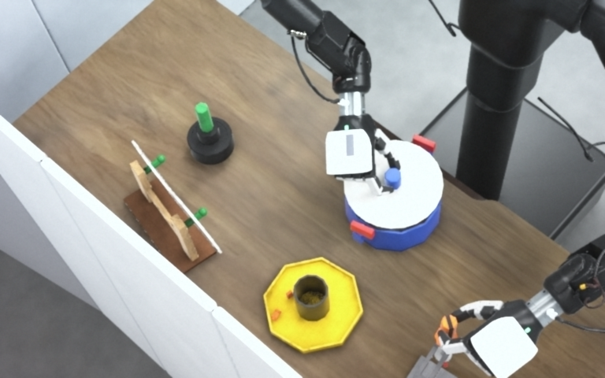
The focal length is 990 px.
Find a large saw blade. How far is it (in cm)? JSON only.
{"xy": [209, 239], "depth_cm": 180.4}
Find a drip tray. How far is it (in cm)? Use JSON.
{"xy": [337, 310], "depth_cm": 187.2}
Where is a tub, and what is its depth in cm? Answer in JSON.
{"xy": [413, 236], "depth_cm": 188.1}
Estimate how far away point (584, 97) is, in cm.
293.6
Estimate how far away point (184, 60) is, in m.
2.168
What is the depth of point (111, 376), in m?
2.640
